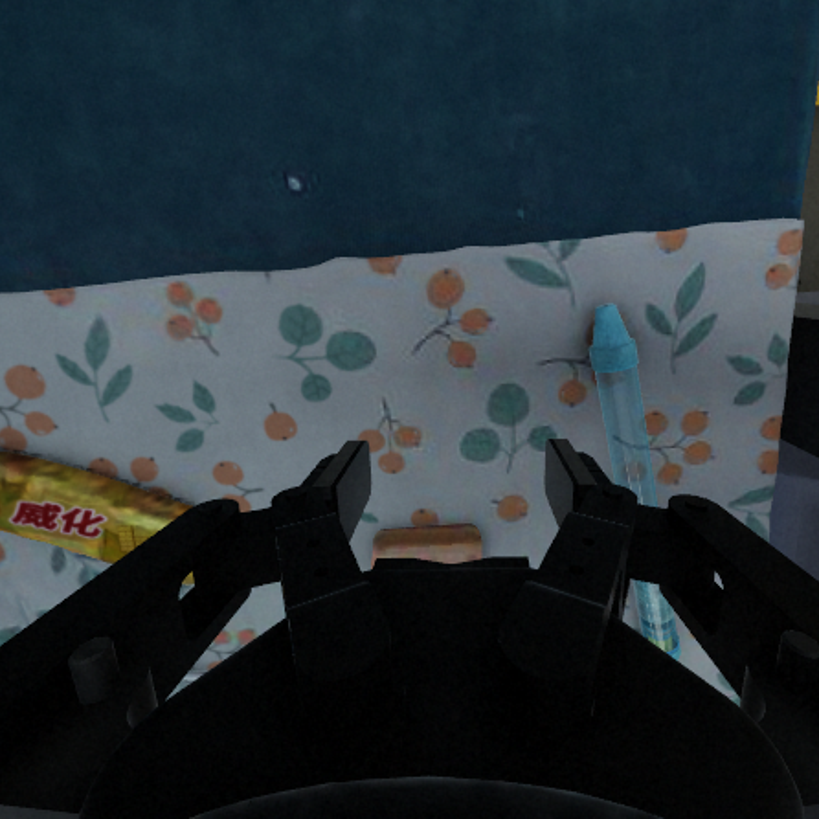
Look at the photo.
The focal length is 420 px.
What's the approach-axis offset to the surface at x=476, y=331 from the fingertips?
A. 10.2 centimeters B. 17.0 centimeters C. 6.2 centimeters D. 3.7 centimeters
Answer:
B
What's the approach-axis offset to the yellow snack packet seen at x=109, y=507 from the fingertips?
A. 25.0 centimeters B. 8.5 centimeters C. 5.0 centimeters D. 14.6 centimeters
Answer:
D
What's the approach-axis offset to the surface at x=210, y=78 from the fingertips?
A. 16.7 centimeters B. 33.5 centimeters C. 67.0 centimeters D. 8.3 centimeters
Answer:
A
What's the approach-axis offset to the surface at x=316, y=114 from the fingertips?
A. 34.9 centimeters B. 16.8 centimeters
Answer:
B
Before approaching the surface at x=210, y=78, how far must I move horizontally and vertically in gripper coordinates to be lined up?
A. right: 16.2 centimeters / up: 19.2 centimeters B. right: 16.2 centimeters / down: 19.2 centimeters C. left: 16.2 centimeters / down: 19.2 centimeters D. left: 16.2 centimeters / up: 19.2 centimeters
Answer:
D
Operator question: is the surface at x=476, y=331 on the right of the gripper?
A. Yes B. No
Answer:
A
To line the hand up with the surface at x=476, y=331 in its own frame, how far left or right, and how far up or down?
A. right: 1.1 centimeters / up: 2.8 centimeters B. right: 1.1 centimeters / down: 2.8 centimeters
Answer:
A
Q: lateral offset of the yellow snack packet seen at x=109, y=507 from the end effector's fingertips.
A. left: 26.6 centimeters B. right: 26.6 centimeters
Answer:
A
